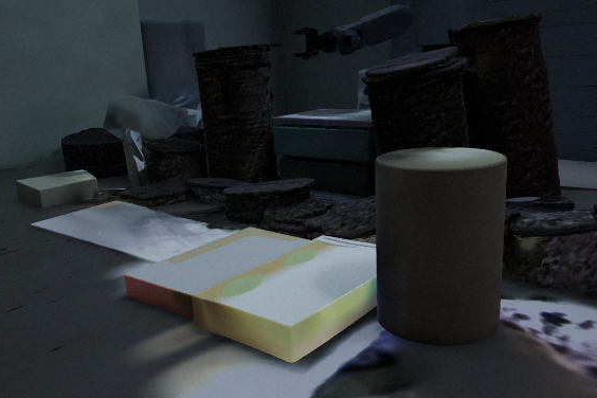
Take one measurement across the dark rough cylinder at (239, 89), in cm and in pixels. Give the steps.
Real size: about 20.1 cm
Opposite edges: (199, 93), (269, 87)
Size in the image = sqrt((269 - 199)^2 + (93 - 87)^2) = 70 px
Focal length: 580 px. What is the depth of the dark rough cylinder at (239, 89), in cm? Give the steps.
Distance = focal length * real size / size in the image = 580 * 20.1 / 70 = 166.5 cm
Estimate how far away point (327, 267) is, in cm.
86.0
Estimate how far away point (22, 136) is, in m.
2.236
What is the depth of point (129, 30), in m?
2.455
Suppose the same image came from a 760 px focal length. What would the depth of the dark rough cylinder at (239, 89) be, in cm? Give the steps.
Distance = focal length * real size / size in the image = 760 * 20.1 / 70 = 218.2 cm
